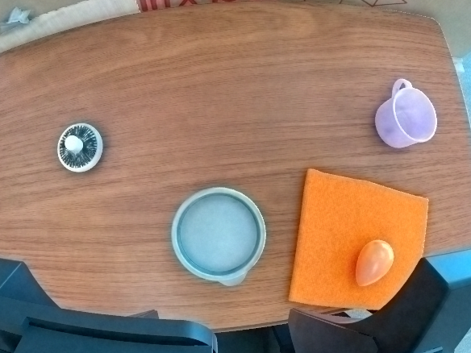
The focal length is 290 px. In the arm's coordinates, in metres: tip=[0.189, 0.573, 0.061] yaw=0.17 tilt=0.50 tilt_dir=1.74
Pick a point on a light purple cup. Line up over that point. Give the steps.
Light purple cup: at (406, 112)
Spot straight below the gripper: (223, 276)
Offset right in the picture ≈ 0.193 m
Offset up in the picture ≈ 0.156 m
Picture right, in the arm's axes = (cos(yaw), sin(yaw)) = (cos(0.17), sin(0.17)) = (0.986, 0.169)
Picture up, in the arm's axes = (-sin(yaw), cos(yaw)) = (-0.169, 0.986)
Move = offset right × picture right + offset up × picture up = 0.193 × (0.986, 0.169) + 0.156 × (-0.169, 0.986) = (0.164, 0.186) m
Goal = tip + move = (0.189, 0.573) + (0.164, 0.186) = (0.353, 0.759) m
Length of the move = √(0.164² + 0.186²) = 0.248 m
Lined up before moving (within 0.02 m)? 0.248 ≥ 0.02, so no
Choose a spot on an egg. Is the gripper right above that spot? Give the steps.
Egg: at (367, 264)
Spot straight below the gripper: (223, 276)
Offset right in the picture ≈ 0.122 m
Offset up in the picture ≈ 0.009 m
Picture right, in the arm's axes = (cos(yaw), sin(yaw)) = (cos(0.17), sin(0.17)) = (0.986, 0.169)
Picture up, in the arm's axes = (-sin(yaw), cos(yaw)) = (-0.169, 0.986)
Move = offset right × picture right + offset up × picture up = 0.122 × (0.986, 0.169) + 0.009 × (-0.169, 0.986) = (0.119, 0.029) m
Goal = tip + move = (0.189, 0.573) + (0.119, 0.029) = (0.308, 0.602) m
Length of the move = √(0.119² + 0.029²) = 0.122 m
Lined up (within 0.02 m)? 0.122 ≥ 0.02, so no
